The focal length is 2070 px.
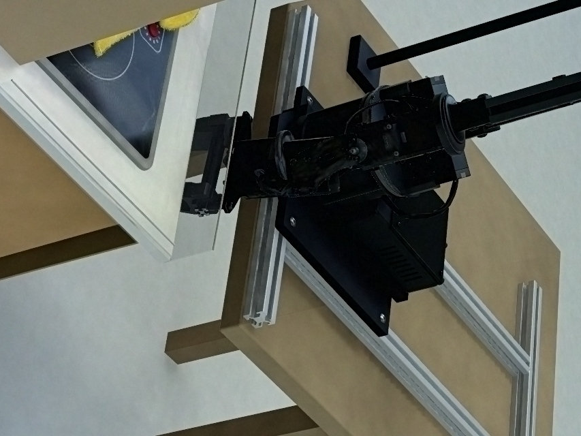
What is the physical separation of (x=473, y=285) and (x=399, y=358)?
250 millimetres

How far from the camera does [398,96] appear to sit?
69.08 inches

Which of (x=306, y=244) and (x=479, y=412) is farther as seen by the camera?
(x=479, y=412)

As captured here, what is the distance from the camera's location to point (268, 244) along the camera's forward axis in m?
1.75

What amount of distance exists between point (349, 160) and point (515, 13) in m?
0.36

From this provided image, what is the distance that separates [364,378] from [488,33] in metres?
0.35

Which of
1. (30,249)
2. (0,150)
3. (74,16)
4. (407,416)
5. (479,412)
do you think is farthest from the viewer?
(479,412)

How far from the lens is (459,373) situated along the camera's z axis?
6.716 ft

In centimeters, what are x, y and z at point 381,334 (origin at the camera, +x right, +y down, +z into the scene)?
(8.2, 10.4, 186.3)

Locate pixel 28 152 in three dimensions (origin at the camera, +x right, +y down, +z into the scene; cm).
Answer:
(-20.0, -5.0, 158.7)

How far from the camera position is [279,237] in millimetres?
1766

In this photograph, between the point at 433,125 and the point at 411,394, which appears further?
the point at 411,394

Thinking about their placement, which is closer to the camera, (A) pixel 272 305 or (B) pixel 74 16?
(B) pixel 74 16

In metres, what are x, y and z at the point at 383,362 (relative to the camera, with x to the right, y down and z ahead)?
(0.086, 0.133, 1.907)

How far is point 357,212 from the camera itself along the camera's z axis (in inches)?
70.68

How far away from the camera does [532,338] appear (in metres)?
2.17

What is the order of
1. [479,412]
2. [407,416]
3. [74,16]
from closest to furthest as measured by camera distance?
[74,16] → [407,416] → [479,412]

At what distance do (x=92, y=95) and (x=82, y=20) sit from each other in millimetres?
123

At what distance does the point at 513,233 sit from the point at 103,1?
2.993 feet

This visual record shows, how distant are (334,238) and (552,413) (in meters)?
0.51

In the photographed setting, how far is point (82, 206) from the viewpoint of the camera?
1637 millimetres

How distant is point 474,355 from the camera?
2.09 metres

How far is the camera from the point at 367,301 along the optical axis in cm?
184.7
